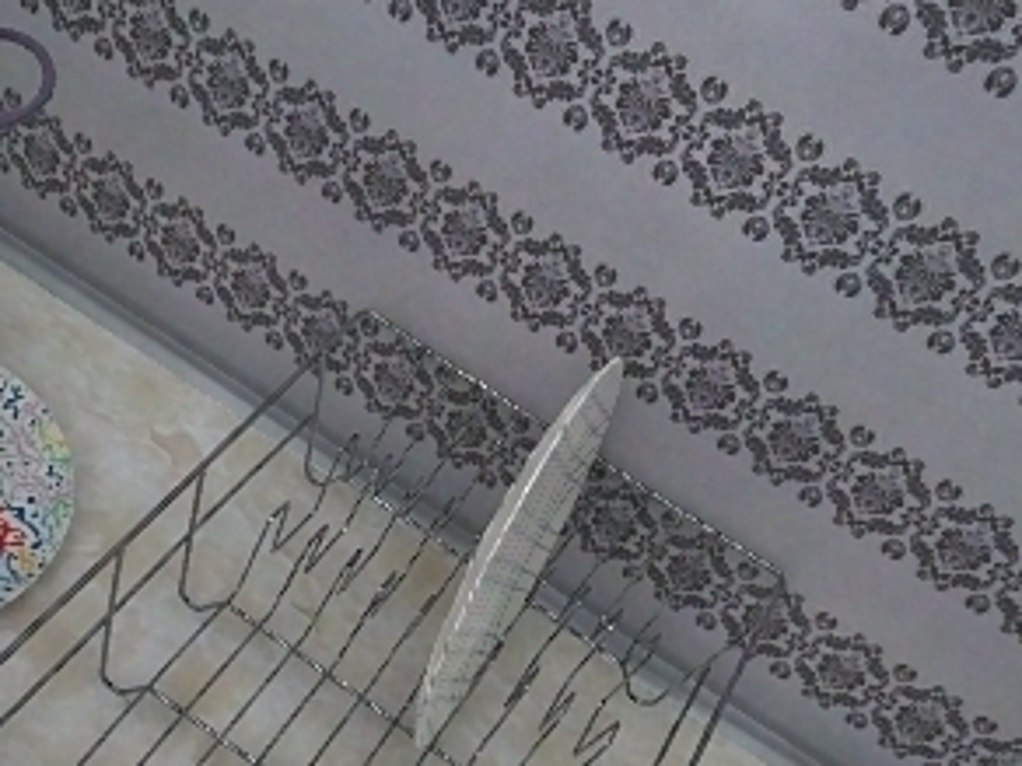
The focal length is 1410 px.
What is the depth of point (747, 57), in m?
0.738
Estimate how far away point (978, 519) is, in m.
0.828
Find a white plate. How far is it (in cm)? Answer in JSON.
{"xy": [565, 480], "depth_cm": 90.7}
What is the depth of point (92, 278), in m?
1.043
